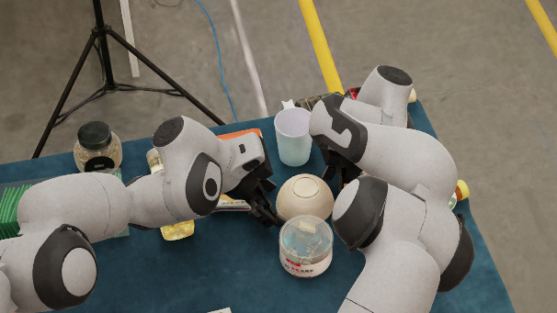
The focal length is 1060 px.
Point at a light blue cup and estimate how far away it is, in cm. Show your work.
Position in the image: (287, 127)
Endpoints: (290, 99), (295, 165)
Apparent size = sqrt((295 - 290)**2 + (165 - 99)**2) = 66 px
Actual size ~ 13.7 cm
Depth = focal length * actual size / apparent size = 1060 * 13.7 / 66 = 220.0 cm
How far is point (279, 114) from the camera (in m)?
2.144
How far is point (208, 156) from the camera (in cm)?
185.7
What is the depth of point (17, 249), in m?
1.488
